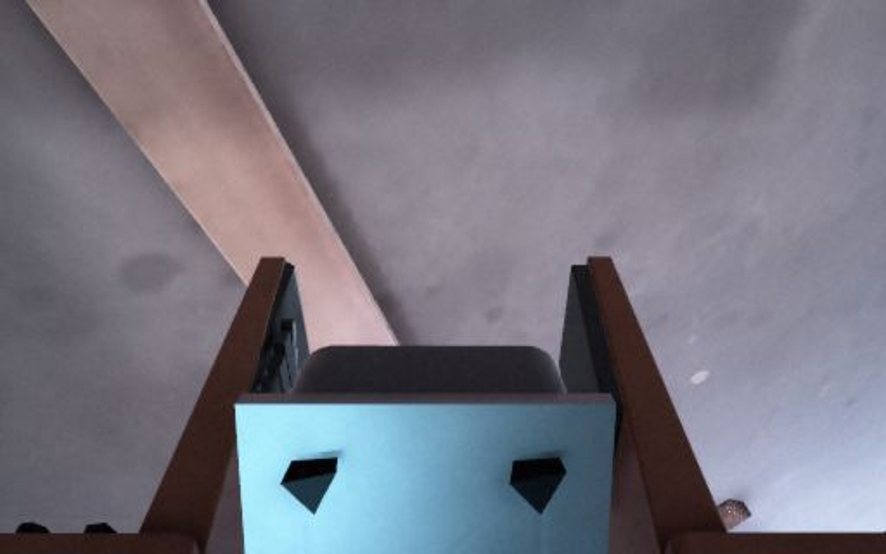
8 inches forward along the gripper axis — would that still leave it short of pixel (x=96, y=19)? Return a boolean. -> false
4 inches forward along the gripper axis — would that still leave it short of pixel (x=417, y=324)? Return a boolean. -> true
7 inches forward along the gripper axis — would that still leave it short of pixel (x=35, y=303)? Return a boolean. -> false
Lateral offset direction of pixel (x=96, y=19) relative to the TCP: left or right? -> left
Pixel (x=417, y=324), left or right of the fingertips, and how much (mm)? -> left by 11 millimeters
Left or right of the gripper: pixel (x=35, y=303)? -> left
